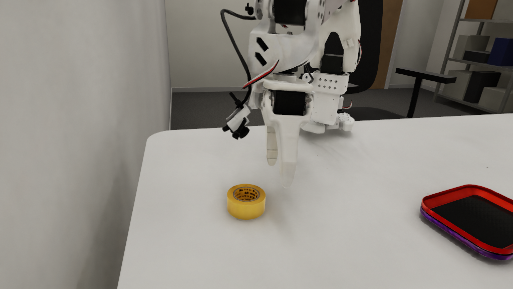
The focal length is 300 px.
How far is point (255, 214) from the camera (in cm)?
31.2
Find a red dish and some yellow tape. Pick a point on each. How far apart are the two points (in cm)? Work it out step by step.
Red dish: at (476, 223), depth ≈ 30.8 cm
Yellow tape: at (238, 206), depth ≈ 30.6 cm
Offset in the image plane ≈ 24.6 cm
Depth offset = 30.8 − 30.6 = 0.2 cm
Distance = √(offset in the image plane² + depth offset²) = √(24.6² + 0.2²) = 24.6 cm
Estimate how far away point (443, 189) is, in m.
0.383
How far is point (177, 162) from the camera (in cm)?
42.2
